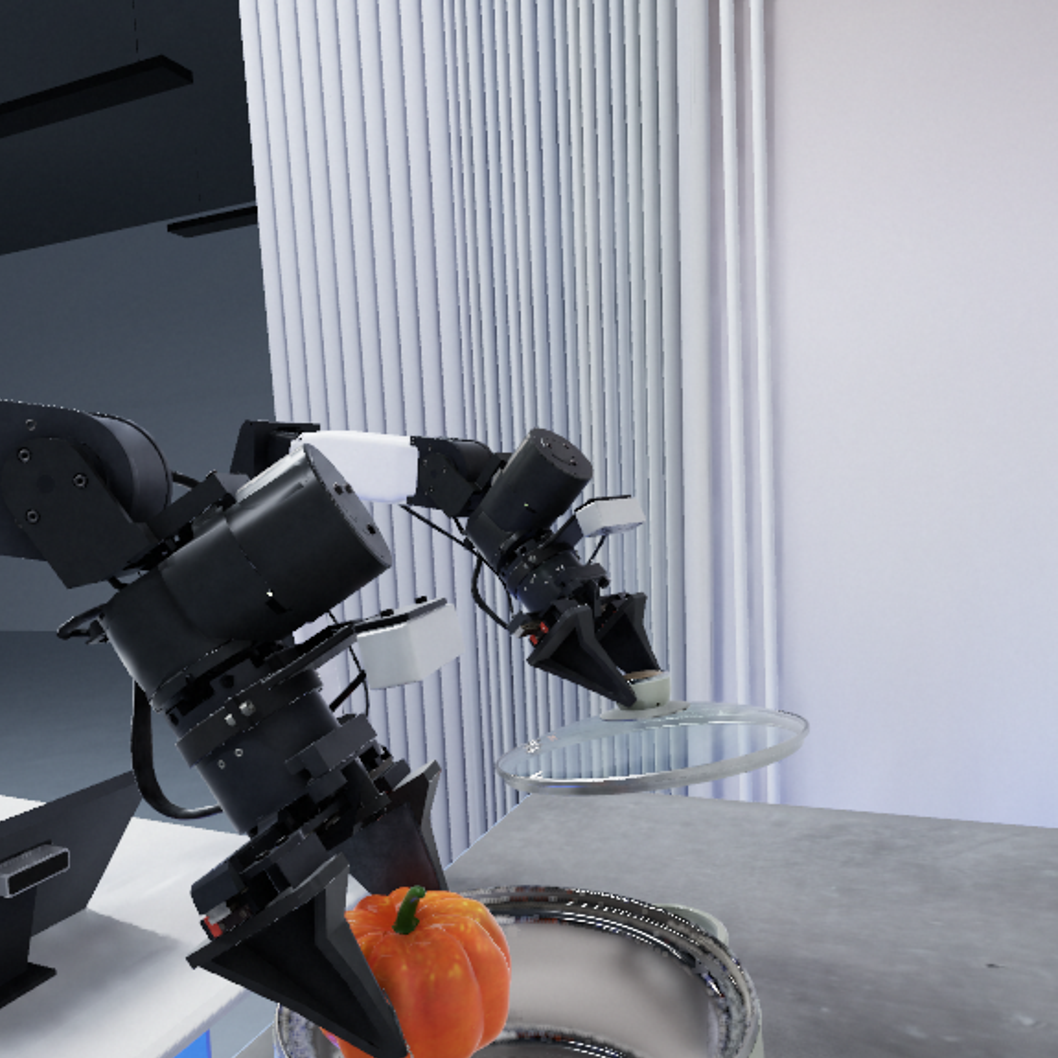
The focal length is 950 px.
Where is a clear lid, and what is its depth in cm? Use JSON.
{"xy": [589, 751], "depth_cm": 66.0}
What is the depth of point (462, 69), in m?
1.834
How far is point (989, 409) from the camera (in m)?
1.564
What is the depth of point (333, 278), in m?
2.004
